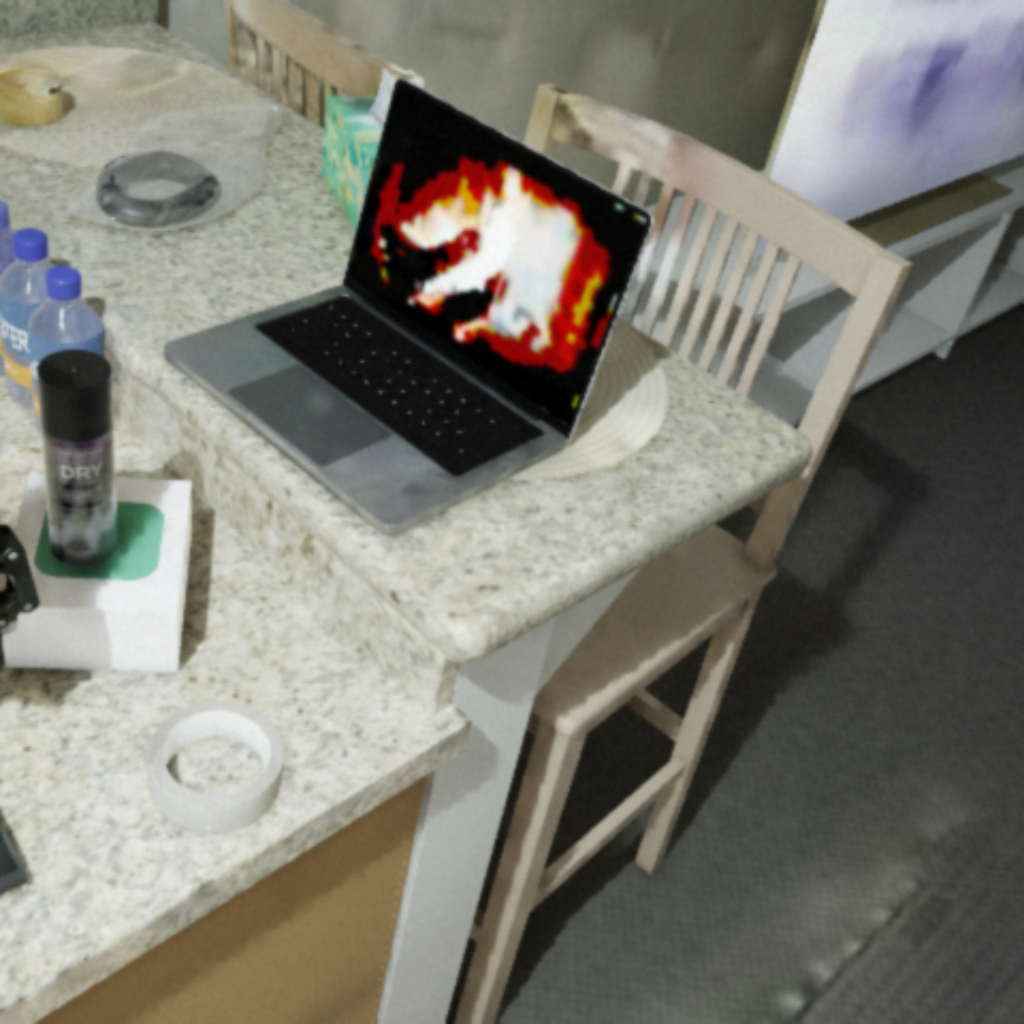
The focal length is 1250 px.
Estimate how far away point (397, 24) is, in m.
2.165
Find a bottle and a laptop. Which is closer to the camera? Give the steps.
Bottle: at (75, 483), depth ≈ 92.9 cm
Laptop: at (538, 261), depth ≈ 109.6 cm
Comparison: 92.9 < 109.6
Answer: bottle
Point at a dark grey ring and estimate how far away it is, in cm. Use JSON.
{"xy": [212, 161], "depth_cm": 139.5}
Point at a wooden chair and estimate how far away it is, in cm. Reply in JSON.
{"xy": [647, 628], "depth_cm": 139.6}
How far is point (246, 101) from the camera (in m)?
1.607
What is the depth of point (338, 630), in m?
1.072
